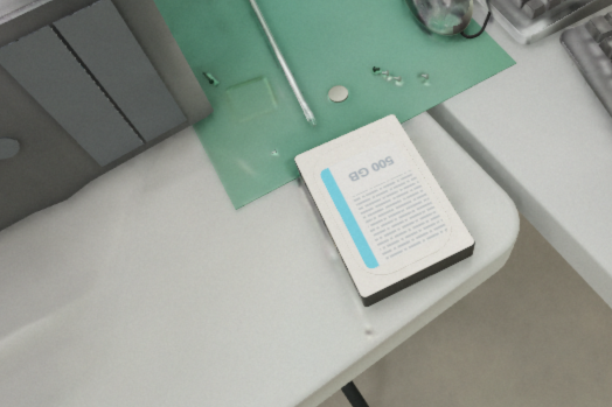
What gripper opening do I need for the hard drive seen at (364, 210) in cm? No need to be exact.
About 10 cm, judging by the image.
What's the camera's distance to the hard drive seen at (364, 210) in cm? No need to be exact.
Somewhere near 45 cm.
